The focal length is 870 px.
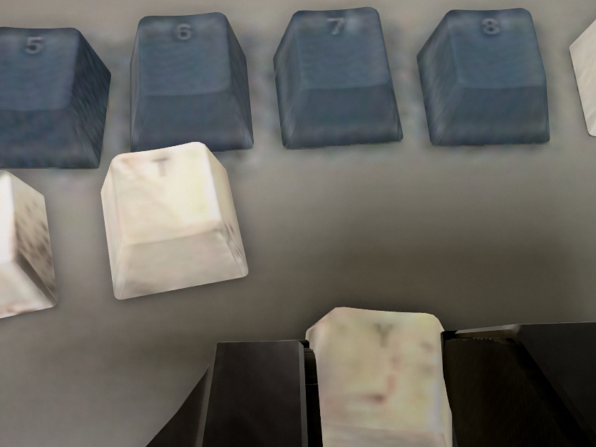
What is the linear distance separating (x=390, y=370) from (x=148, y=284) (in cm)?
3.6

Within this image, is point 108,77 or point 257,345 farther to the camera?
point 108,77

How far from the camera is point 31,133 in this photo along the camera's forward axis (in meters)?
0.122

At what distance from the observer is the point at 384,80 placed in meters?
0.123

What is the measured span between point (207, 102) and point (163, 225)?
2.1 cm

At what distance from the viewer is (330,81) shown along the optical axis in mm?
123

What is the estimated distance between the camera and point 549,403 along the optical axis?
5.9 cm

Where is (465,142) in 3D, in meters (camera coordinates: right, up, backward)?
(0.025, 0.012, -0.130)

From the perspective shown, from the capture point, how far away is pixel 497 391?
73 mm

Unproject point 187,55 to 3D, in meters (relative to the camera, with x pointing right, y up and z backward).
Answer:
(-0.016, 0.024, -0.124)

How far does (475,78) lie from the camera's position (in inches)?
4.87

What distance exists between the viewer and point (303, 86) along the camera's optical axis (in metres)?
0.122

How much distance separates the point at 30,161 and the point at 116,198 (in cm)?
2.0

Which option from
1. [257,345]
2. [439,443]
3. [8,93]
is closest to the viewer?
[257,345]

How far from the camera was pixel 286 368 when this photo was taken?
0.216 ft

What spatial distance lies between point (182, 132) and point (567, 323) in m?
0.070
